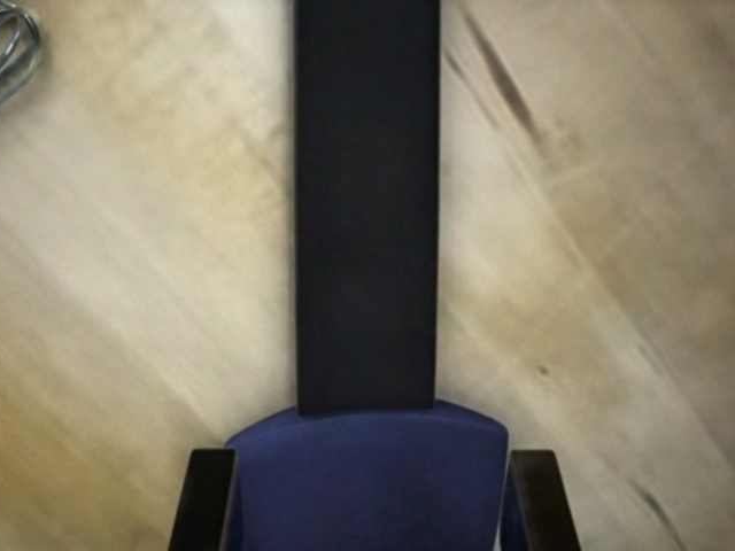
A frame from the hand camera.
how far behind the metal whisk at (7, 6), depth-wise, is the spot at pixel (540, 200) in m? Reply in plain English.

The spot at pixel (540, 200) sits 0.031 m further back.

Measure the straight-line distance from the spot at pixel (32, 495) to the metal whisk at (7, 6). Give it in m. Reply in plain English.

Around 0.127 m.

What is the depth value of the spot at pixel (655, 374) in m? Reply in plain English.

0.219 m or so.

Looking at this photo, is the spot at pixel (307, 186) farther from the camera than the spot at pixel (32, 495)? Write 1 for yes and 0 for no.

0

